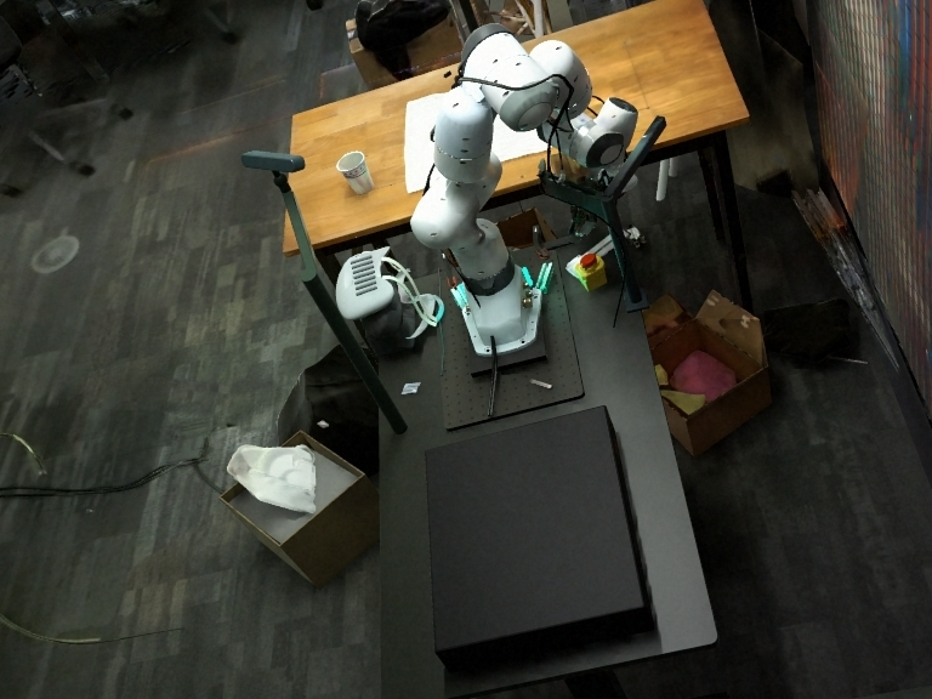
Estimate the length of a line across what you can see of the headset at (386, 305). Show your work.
Actual span ≈ 23.5 cm
Edges: (345, 263), (417, 336)
Span in pixels = sqrt((417 - 345)^2 + (336 - 263)^2) = 103 px
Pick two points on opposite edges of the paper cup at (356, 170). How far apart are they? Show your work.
Actual span ≈ 10.8 cm
Edges: (345, 155), (371, 189)
Span in pixels = sqrt((371 - 345)^2 + (189 - 155)^2) = 43 px
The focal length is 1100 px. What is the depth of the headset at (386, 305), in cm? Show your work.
Distance = focal length * actual span / span in pixels = 1100 * 23.5 / 103 = 251.0 cm
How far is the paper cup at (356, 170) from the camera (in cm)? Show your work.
Distance = focal length * actual span / span in pixels = 1100 * 10.8 / 43 = 276.3 cm
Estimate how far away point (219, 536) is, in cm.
339.7
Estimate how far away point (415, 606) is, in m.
2.11
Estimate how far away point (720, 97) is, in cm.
266.5
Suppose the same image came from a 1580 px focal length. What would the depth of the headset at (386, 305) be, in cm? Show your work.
Distance = focal length * actual span / span in pixels = 1580 * 23.5 / 103 = 360.5 cm
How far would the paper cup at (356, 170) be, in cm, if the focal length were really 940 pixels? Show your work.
Distance = focal length * actual span / span in pixels = 940 * 10.8 / 43 = 236.1 cm
